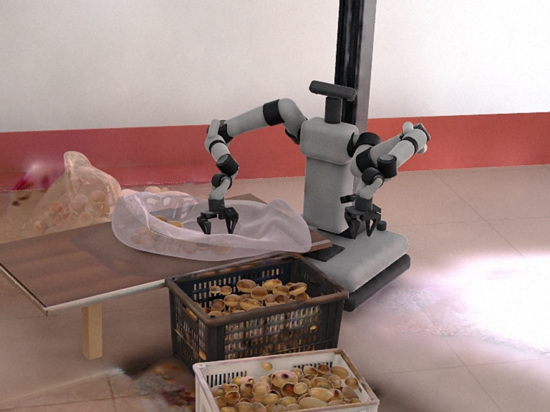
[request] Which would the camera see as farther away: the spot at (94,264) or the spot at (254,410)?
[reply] spot at (94,264)
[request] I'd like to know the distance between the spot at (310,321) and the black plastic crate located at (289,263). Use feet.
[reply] 1.1
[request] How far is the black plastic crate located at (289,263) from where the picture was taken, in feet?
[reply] 13.5
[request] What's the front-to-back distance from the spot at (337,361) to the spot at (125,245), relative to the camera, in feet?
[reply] 2.1
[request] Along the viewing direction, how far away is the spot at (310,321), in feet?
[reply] 12.7
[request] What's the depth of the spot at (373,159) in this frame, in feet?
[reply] 13.4
